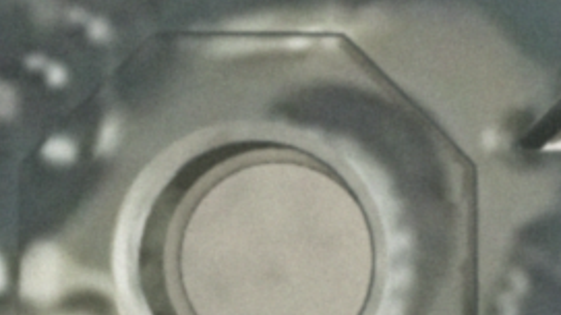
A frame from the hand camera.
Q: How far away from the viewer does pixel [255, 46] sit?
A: approximately 0.111 metres
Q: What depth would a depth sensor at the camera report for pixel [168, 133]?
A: approximately 0.110 metres
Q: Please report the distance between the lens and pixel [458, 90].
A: approximately 0.108 metres
